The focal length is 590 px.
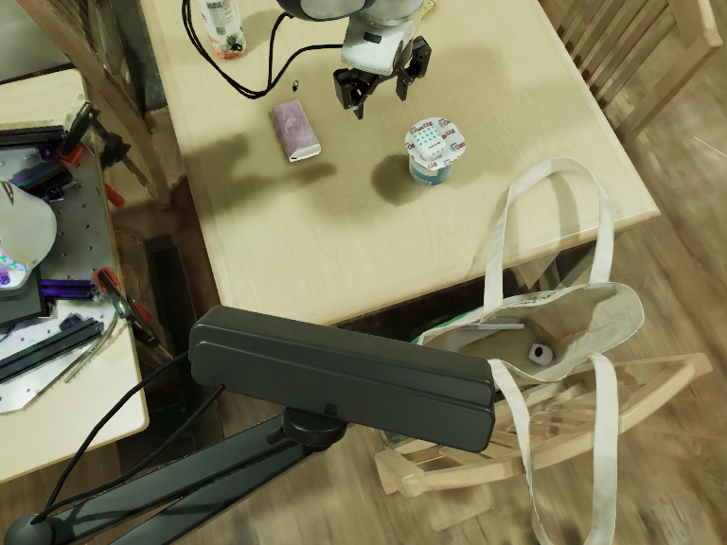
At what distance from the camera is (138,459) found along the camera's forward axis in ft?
5.00

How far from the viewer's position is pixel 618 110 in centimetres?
203.5

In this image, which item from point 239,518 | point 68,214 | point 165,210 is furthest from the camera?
point 165,210

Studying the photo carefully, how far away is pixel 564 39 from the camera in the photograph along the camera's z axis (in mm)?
2144

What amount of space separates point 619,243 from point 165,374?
4.676 ft

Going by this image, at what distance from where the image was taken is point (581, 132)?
1086 mm

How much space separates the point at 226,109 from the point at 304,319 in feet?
1.42

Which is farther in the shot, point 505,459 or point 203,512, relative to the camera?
point 505,459

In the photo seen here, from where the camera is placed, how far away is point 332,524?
61.21 inches

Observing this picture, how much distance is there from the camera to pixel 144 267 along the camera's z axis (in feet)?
5.94

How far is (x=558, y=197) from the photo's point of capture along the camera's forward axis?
3.404 ft

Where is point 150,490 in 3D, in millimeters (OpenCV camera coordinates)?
(-143, 146, 397)

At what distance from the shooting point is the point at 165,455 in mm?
1528

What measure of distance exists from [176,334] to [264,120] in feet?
2.58

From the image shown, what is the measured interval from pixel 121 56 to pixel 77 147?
2.223 ft

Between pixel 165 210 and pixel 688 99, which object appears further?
pixel 688 99

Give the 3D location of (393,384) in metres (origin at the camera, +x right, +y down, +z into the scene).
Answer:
(0.017, 0.062, 0.329)
